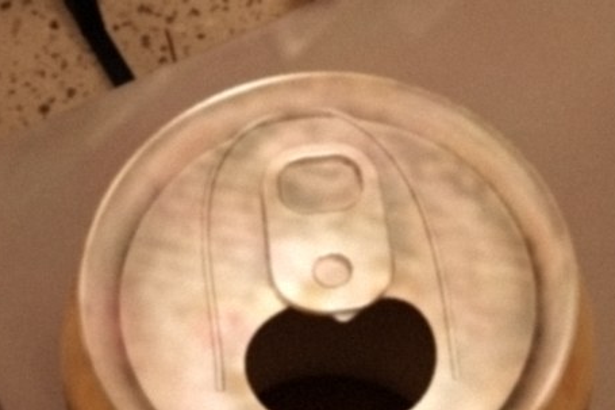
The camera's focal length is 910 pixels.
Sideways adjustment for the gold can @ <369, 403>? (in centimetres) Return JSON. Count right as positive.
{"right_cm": 0.7}
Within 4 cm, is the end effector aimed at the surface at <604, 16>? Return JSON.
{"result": false}
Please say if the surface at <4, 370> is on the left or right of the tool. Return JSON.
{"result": "left"}
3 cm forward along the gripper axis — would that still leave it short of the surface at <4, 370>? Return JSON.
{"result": true}
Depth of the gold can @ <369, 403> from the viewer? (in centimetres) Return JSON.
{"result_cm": 21.0}
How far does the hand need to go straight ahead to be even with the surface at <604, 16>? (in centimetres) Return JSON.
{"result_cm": 15.9}
